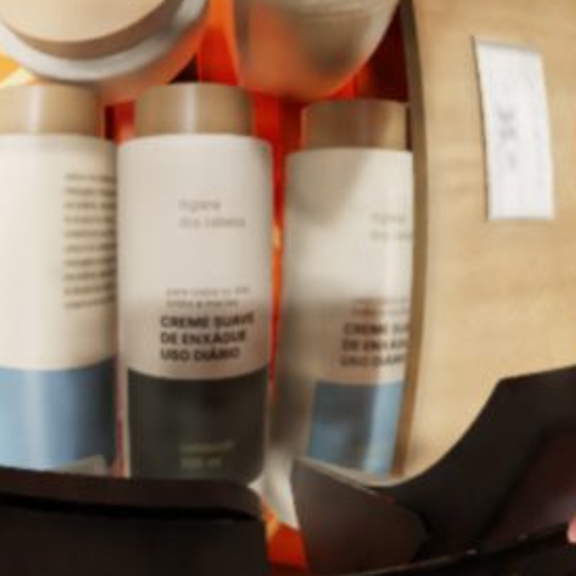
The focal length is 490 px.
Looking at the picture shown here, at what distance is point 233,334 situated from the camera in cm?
16.0

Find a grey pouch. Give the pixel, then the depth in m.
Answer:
(319, 3), 0.109 m

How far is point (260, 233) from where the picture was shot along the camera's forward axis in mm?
164

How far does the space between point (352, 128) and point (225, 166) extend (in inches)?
1.90

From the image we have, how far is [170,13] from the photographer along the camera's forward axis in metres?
0.141

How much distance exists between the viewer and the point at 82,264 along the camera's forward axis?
5.98 inches

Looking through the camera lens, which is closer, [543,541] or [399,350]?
[543,541]

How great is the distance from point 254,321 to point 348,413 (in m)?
0.047

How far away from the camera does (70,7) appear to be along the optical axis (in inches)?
4.80

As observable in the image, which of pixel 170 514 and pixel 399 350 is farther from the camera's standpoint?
pixel 399 350

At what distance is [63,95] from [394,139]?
0.117m

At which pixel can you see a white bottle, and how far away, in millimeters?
[202,317], 154 millimeters

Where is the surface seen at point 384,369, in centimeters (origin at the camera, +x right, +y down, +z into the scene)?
(3.4, 2.9, 17.0)

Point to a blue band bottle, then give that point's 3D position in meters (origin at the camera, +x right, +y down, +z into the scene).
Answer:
(57, 223), at (-0.074, -0.020, 0.143)

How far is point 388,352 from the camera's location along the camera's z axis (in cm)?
17.0

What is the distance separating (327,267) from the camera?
16.6cm

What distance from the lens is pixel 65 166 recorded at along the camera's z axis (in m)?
0.142

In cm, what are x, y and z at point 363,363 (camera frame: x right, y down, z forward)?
(2.7, 2.6, 16.8)

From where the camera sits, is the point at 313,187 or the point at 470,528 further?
the point at 313,187

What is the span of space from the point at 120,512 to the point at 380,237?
13.8 cm
